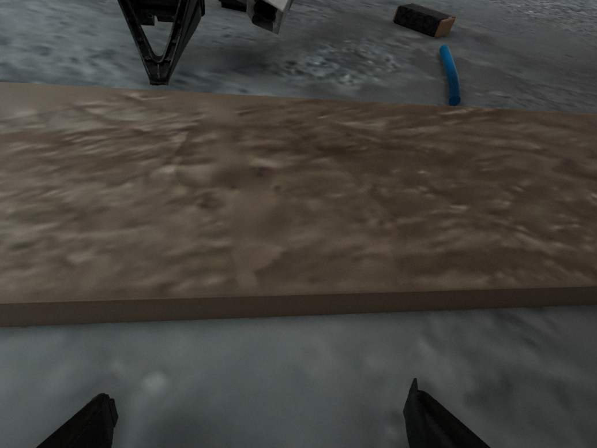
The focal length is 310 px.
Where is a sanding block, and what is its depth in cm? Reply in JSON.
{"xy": [404, 13], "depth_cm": 44.4}
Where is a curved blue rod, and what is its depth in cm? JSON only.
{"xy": [452, 85], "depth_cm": 30.2}
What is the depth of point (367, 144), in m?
0.194
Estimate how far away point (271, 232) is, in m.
0.138
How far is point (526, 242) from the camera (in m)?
0.150
